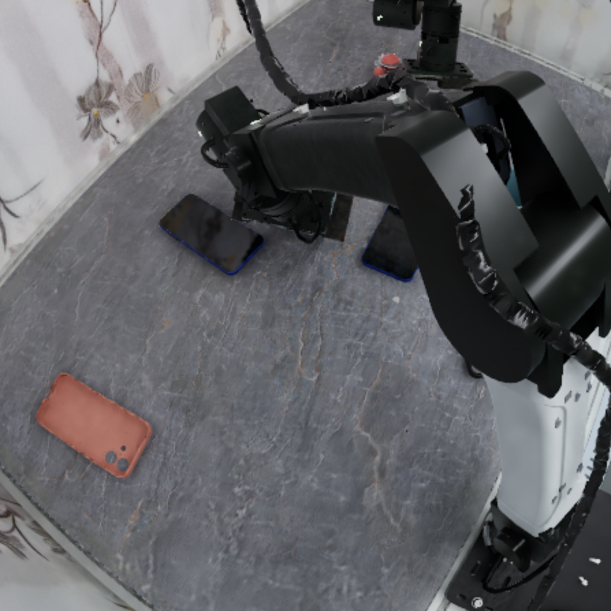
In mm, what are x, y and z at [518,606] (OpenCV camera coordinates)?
(223, 328, 413)

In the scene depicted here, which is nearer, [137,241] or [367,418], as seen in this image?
[367,418]

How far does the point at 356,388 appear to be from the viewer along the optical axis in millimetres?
544

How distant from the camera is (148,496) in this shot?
496 millimetres

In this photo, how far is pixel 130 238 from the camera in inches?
25.64

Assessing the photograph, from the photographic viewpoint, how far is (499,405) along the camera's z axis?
27.0cm

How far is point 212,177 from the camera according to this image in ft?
2.278

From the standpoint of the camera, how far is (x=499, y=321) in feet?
0.618

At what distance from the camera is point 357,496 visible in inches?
19.27

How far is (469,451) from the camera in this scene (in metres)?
0.503

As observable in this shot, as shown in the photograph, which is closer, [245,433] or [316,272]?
[245,433]

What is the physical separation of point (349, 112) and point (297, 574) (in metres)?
0.441

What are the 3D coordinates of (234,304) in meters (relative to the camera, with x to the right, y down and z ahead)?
(-0.089, -0.001, 0.599)

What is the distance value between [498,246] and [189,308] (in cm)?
47.8

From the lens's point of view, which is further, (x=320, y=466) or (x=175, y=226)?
(x=175, y=226)

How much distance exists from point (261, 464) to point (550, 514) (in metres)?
0.309

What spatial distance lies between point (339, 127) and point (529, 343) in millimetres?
157
